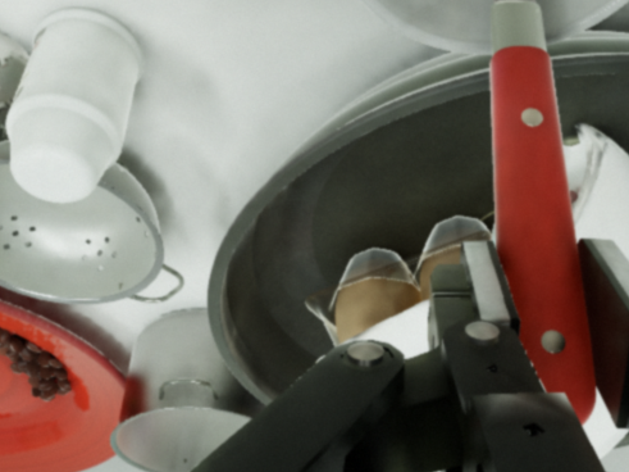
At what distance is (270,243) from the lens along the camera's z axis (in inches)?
15.82

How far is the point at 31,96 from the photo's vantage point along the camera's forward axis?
28.5cm

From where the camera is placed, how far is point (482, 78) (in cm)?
26.1

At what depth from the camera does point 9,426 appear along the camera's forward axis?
582 millimetres

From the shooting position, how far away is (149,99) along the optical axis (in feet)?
1.148

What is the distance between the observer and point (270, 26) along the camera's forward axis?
1.048 feet

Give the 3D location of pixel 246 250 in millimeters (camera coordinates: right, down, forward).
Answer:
(-31, 7, 380)

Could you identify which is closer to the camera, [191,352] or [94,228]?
[94,228]

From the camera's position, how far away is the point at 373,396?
110 mm

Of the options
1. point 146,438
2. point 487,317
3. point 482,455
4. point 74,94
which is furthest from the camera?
point 146,438

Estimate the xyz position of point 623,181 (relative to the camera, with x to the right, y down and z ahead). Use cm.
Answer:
(13.3, -2.3, 33.9)

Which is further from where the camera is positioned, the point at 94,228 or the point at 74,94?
the point at 94,228

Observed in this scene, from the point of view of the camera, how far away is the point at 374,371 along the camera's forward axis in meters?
0.116

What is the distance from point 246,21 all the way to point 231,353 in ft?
0.530

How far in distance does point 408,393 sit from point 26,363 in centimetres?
43.1

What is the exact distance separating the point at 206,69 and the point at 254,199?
0.065 meters

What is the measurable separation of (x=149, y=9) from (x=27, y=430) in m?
0.373
